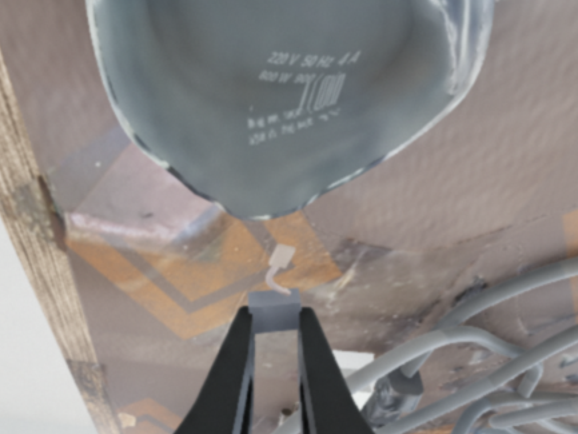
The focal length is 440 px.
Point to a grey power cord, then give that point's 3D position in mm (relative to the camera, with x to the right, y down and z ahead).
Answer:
(393, 373), at (66, 100, 279)

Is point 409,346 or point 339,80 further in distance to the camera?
point 409,346

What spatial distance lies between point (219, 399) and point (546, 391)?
323 mm

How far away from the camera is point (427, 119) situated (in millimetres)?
117

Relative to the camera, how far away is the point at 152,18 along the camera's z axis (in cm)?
13.4

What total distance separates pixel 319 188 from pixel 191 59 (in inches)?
2.54

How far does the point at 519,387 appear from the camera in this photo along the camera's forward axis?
1.011 ft

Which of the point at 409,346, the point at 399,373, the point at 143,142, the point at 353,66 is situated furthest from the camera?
the point at 399,373

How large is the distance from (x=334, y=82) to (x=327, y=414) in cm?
11.0

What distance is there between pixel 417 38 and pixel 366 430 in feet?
0.368

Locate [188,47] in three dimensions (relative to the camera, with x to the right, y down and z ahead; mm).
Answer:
(-33, -56, 145)

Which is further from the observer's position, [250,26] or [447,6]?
[250,26]

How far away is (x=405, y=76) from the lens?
134mm

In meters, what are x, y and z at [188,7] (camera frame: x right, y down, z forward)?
(-0.031, -0.066, 0.136)

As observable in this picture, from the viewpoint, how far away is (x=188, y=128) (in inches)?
5.53

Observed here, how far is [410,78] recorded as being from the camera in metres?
0.132

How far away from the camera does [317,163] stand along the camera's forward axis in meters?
0.133

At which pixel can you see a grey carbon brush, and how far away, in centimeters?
[263, 305], 10.0 centimeters

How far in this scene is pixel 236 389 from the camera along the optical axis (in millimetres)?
78
